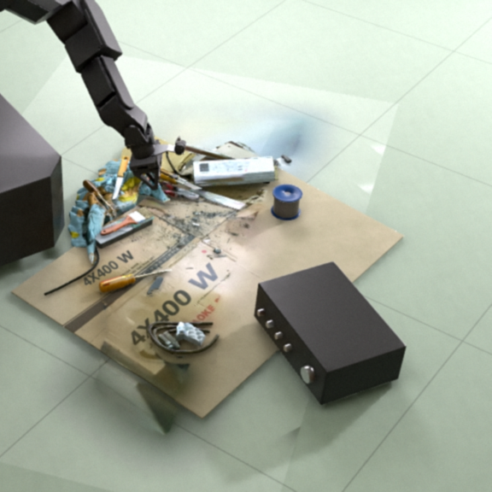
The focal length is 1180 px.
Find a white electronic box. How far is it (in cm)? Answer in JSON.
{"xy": [245, 169], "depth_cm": 310.0}
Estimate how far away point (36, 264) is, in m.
2.876
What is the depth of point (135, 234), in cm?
295.9
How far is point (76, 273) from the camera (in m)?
2.837
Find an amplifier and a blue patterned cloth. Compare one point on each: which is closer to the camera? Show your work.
Amplifier: pixel (330, 327), depth ≈ 254.7 cm
Blue patterned cloth: pixel (82, 225), depth ≈ 296.4 cm
Comparison: 254.7 < 296.4
Answer: amplifier
